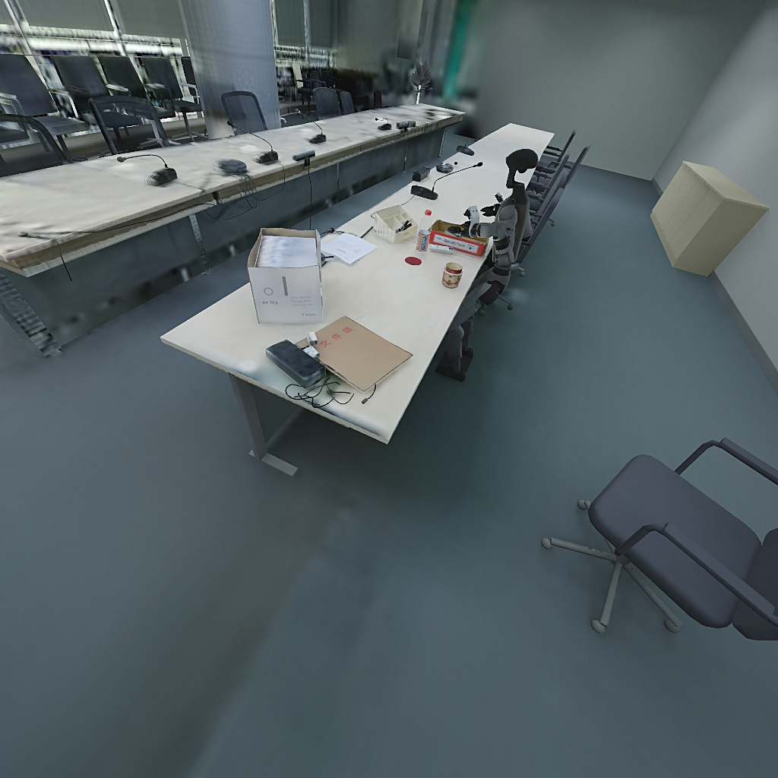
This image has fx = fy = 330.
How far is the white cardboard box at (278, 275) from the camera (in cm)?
107.2
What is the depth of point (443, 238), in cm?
185.4
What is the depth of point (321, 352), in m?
1.129
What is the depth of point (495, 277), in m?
1.771
